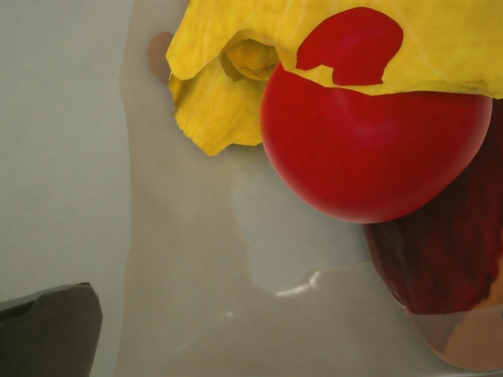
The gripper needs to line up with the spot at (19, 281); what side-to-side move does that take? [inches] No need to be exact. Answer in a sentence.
Compared with the fingertips, the spot at (19, 281) sits off to the side by 4 in left.
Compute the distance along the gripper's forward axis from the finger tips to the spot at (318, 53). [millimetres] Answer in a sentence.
The spot at (318, 53) lies ahead of the gripper tips, along the gripper axis, by 68 mm.
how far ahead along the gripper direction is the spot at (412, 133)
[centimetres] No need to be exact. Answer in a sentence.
Moving straight along its axis, the tool tip reaches the level of the spot at (412, 133) after 5 cm.
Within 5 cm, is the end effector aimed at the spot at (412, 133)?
yes
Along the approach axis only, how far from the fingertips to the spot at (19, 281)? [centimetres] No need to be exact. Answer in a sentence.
The spot at (19, 281) lies ahead of the gripper tips, along the gripper axis, by 7 cm.
